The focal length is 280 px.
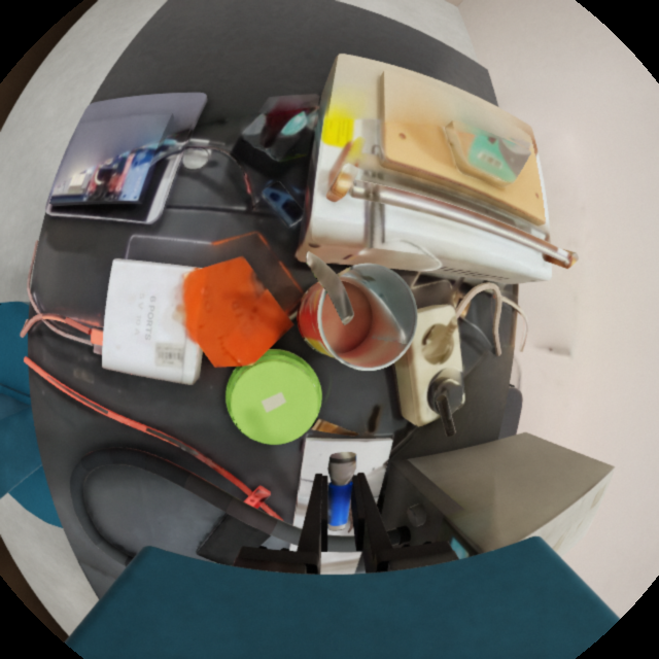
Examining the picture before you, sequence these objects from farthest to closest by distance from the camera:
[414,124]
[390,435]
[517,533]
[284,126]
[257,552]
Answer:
[390,435]
[284,126]
[414,124]
[517,533]
[257,552]

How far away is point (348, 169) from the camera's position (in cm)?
13.3

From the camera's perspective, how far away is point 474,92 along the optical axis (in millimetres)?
294

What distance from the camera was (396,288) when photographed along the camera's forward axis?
0.623 feet

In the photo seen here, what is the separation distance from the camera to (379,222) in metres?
0.187

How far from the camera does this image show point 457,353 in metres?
0.253

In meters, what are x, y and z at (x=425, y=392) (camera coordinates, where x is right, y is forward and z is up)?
(0.088, 0.246, -0.058)

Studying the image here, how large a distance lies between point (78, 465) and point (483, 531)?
36.2 cm

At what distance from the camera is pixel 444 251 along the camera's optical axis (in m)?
0.201

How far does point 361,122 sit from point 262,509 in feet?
1.197

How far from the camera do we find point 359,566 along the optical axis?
27.5 centimetres

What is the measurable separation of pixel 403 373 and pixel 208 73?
39.1 centimetres

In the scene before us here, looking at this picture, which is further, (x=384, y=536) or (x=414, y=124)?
(x=414, y=124)

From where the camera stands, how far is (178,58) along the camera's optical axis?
193 mm

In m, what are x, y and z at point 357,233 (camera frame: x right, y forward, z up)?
(0.019, 0.184, 0.065)

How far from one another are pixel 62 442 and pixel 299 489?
26.2 cm

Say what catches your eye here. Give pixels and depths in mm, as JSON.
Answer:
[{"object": "blue handled brush", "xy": [341, 472], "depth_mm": 121}, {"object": "orange cloth scrap", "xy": [226, 334], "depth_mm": 201}, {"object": "red cable", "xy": [256, 494], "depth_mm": 232}, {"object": "grey curved strip", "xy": [345, 306], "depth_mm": 181}, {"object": "machine", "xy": [394, 183], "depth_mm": 189}, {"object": "flat rectangular electronics", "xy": [96, 170], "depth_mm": 171}]

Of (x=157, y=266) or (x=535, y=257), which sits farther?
(x=535, y=257)
